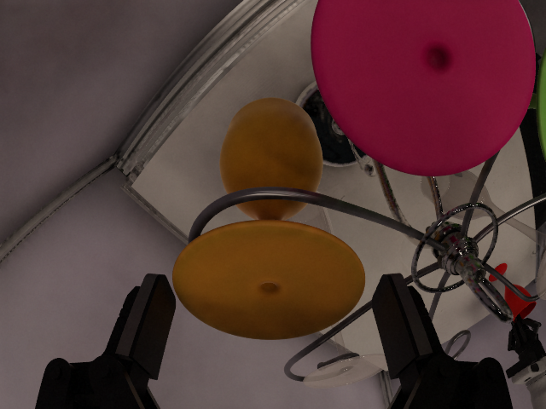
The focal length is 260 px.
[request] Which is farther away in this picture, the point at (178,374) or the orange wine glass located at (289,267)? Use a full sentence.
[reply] Comparing the point at (178,374) with the orange wine glass located at (289,267), the object at greater depth is the point at (178,374).
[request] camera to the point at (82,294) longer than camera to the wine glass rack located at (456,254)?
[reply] Yes
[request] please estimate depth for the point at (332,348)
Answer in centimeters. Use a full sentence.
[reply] From the lens, the point at (332,348) is about 76.3 centimeters away.
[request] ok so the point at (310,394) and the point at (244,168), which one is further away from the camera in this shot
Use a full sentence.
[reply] Of the pair the point at (310,394) and the point at (244,168), the one farther out is the point at (310,394).
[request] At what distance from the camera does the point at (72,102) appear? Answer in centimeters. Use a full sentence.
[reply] In this image, the depth of the point at (72,102) is roughly 19.8 centimeters.
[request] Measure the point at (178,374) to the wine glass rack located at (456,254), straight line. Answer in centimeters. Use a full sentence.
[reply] Taking depth into account, the point at (178,374) and the wine glass rack located at (456,254) are 43.4 centimeters apart.
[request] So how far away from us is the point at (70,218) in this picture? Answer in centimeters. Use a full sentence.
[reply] The camera depth at the point at (70,218) is 35.8 centimeters.
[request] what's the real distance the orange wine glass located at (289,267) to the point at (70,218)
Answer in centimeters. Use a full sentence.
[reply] The point at (70,218) lies at a distance from the orange wine glass located at (289,267) of about 44.9 centimeters.
